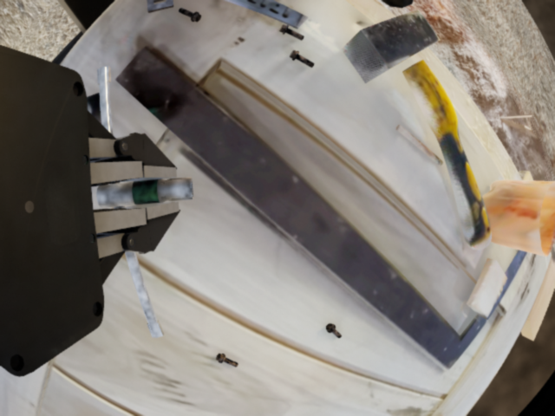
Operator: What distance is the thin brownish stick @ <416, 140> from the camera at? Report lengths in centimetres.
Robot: 25.9 centimetres
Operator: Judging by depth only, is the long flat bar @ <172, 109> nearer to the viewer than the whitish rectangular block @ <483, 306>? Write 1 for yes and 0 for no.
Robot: 1
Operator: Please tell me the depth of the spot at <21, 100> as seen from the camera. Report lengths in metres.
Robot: 0.041 metres
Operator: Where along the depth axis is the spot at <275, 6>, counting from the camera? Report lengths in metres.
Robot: 0.218 metres
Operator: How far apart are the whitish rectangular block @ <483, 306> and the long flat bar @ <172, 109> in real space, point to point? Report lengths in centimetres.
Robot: 46.1 centimetres
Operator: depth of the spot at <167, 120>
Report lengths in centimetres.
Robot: 20.7 centimetres
